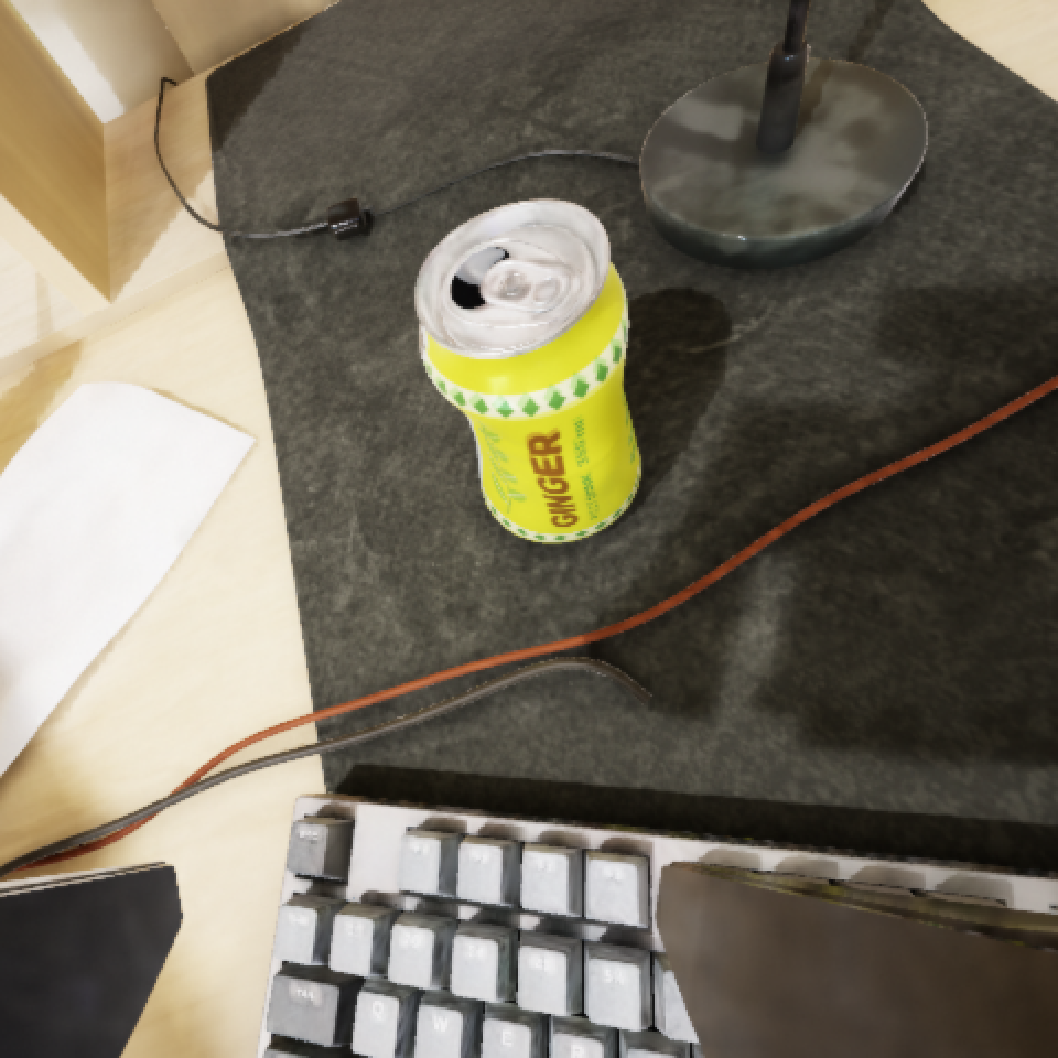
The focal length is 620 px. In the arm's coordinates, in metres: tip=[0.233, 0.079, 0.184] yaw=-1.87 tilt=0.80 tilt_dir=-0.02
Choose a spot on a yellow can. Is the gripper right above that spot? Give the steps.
Yellow can: at (545, 351)
Where the gripper would land: (522, 861)
Gap right in the picture ≈ 0.025 m
Gap up in the picture ≈ 0.121 m
Picture right, in the arm's axes = (cos(yaw), sin(yaw)) = (cos(-1.87), sin(-1.87)) = (-0.295, -0.956)
Picture up, in the arm's axes = (-sin(yaw), cos(yaw)) = (0.956, -0.295)
Move = gap right * picture right + gap up * picture up = 0.025 * (-0.295, -0.956) + 0.121 * (0.956, -0.295) = (0.108, -0.060) m
Target = tip + move = (0.233, 0.079) + (0.108, -0.060) = (0.341, 0.019) m
Distance to move = sqrt(0.108^2 + (-0.060)^2) = 0.124 m
Lined up (within 0.02 m)? 0.124 >= 0.02, so no
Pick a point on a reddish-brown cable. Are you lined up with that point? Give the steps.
Reddish-brown cable: at (732, 563)
Where the gripper would land: (522, 861)
Gap right in the picture ≈ 0.079 m
Gap up in the picture ≈ 0.100 m
Picture right, in the arm's axes = (cos(yaw), sin(yaw)) = (cos(-1.87), sin(-1.87)) = (-0.295, -0.956)
Picture up, in the arm's axes = (-sin(yaw), cos(yaw)) = (0.956, -0.295)
Move = gap right * picture right + gap up * picture up = 0.079 * (-0.295, -0.956) + 0.100 * (0.956, -0.295) = (0.072, -0.105) m
Target = tip + move = (0.233, 0.079) + (0.072, -0.105) = (0.305, -0.026) m
Distance to move = sqrt(0.072^2 + (-0.105)^2) = 0.127 m
Lined up (within 0.02 m)? 0.127 >= 0.02, so no
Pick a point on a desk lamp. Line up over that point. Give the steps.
Desk lamp: at (805, 139)
Where the gripper would land: (522, 861)
Gap right in the picture ≈ 0.143 m
Gap up in the picture ≈ 0.294 m
Picture right, in the arm's axes = (cos(yaw), sin(yaw)) = (cos(-1.87), sin(-1.87)) = (-0.295, -0.956)
Picture up, in the arm's axes = (-sin(yaw), cos(yaw)) = (0.956, -0.295)
Move = gap right * picture right + gap up * picture up = 0.143 * (-0.295, -0.956) + 0.294 * (0.956, -0.295) = (0.239, -0.223) m
Target = tip + move = (0.233, 0.079) + (0.239, -0.223) = (0.472, -0.144) m
Distance to move = sqrt(0.239^2 + (-0.223)^2) = 0.327 m
Lined up already (within 0.02 m)? 0.327 >= 0.02, so no
